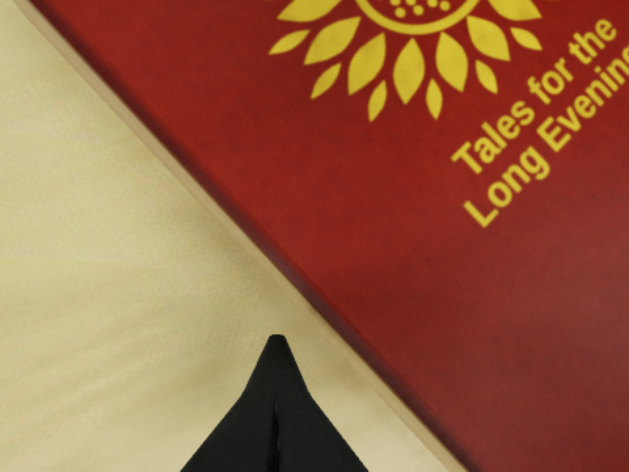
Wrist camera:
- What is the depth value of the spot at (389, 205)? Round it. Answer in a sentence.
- The camera sees the spot at (389, 205) at a depth of 0.10 m.
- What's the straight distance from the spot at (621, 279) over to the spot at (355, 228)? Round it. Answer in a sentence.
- Going straight from the spot at (621, 279) to the spot at (355, 228) covers 0.07 m.
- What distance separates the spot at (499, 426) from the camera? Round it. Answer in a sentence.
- In this image, the depth of the spot at (499, 426) is roughly 0.10 m.
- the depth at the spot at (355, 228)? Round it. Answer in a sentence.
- Relative to the camera, the spot at (355, 228) sits at a depth of 0.10 m.
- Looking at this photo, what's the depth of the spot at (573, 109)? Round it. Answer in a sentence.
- Looking through the camera, the spot at (573, 109) is about 0.11 m away.
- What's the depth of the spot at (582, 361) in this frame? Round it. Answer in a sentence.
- From where the picture was taken, the spot at (582, 361) is about 0.10 m away.
